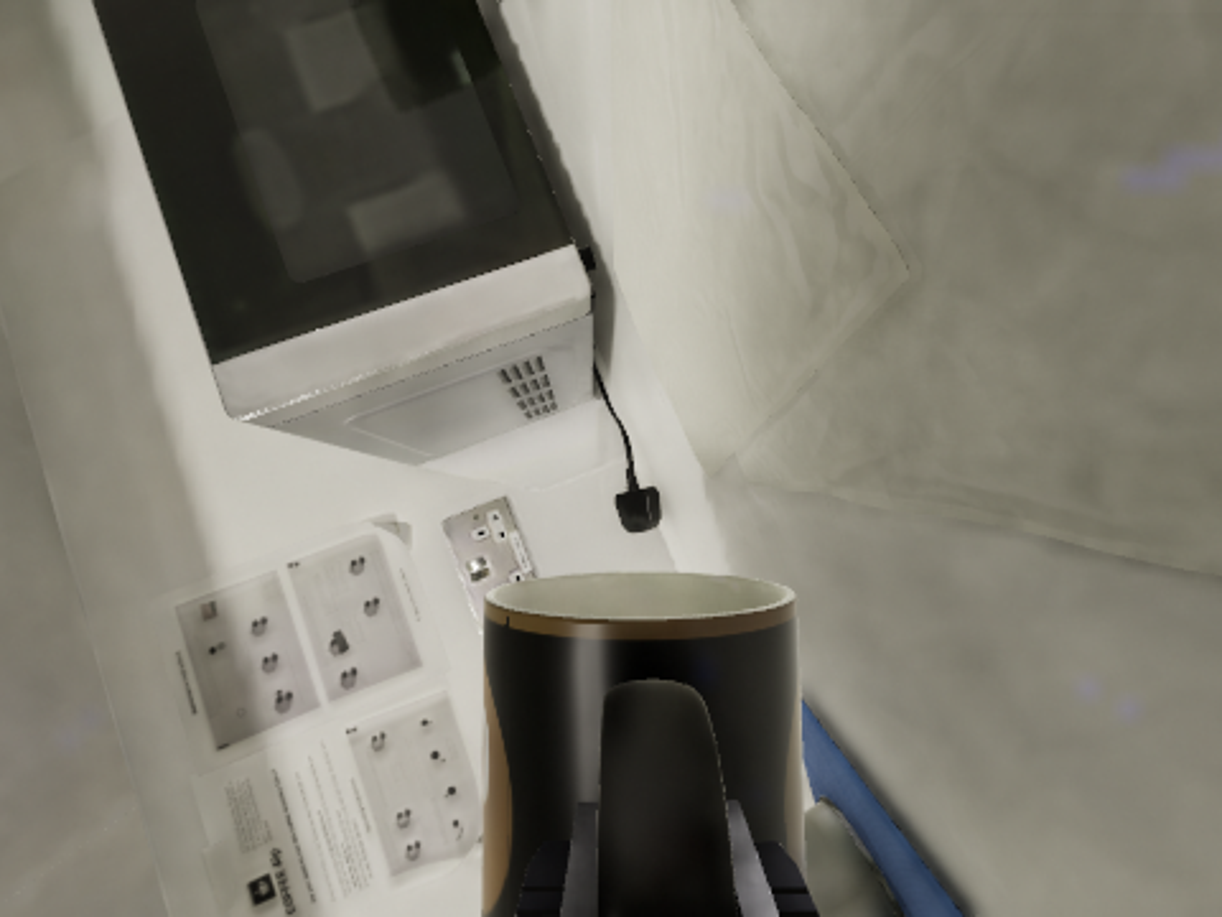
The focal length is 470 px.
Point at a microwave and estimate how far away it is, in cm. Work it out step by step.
Pixel: (350, 289)
Endpoints: (176, 259), (531, 142)
Size in the image = sqrt((531 - 176)^2 + (259 - 142)^2) = 374 px
Actual size: about 23.4 cm
Depth = focal length * actual size / size in the image = 470 * 23.4 / 374 = 29.4 cm
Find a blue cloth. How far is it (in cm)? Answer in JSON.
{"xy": [912, 895], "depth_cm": 20.1}
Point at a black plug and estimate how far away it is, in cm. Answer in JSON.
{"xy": [632, 508], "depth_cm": 49.6}
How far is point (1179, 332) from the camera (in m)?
0.053
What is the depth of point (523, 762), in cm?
10.5
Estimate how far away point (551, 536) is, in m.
0.591
